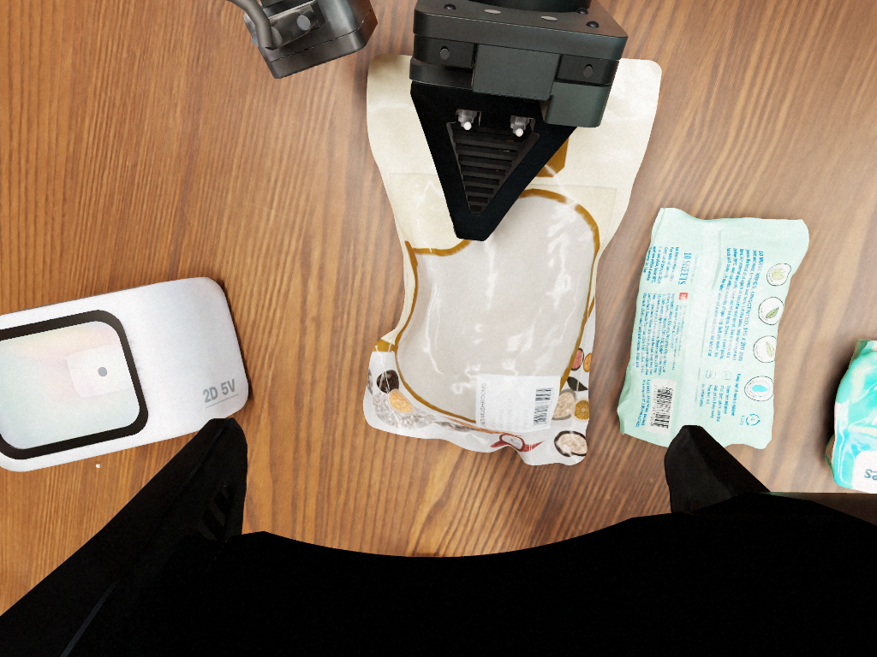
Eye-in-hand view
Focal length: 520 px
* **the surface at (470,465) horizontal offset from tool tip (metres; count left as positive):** -0.015
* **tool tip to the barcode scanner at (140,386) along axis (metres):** 0.116
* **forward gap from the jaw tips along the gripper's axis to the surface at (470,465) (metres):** 0.102
